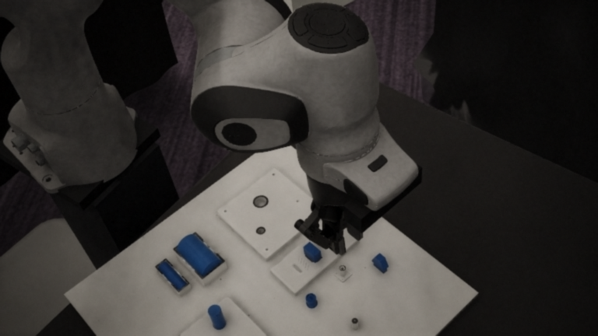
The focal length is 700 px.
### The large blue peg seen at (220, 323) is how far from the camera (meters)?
Looks like 0.860m.

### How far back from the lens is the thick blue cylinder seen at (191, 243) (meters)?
Its depth is about 0.930m.

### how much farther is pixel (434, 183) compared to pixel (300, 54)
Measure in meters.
Pixel (434, 183) is 0.404m farther back.

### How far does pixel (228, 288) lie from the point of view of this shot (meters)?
The depth is 0.921m.

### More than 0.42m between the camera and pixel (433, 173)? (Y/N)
Y.

